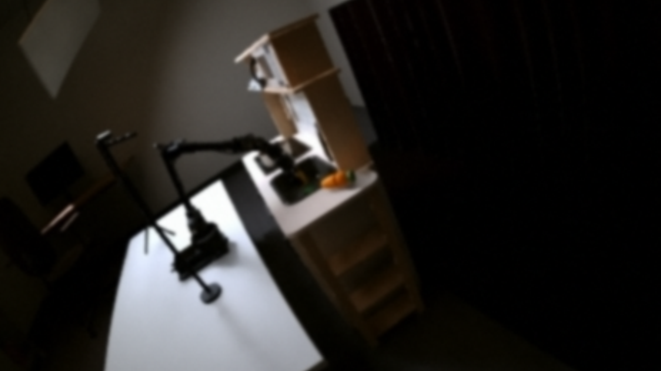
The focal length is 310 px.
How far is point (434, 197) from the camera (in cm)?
152.5
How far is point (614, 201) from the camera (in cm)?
91.4
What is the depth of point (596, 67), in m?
0.785
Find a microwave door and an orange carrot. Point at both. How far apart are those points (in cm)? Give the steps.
Microwave door: pixel (259, 59), depth ≈ 85.1 cm
Orange carrot: pixel (343, 181), depth ≈ 75.5 cm
Difference in the image plane ≈ 43.4 cm
Depth difference = 85.1 - 75.5 = 9.6 cm
Distance = sqrt(difference in the image plane^2 + depth difference^2) = sqrt(43.4^2 + 9.6^2) = 44.4 cm
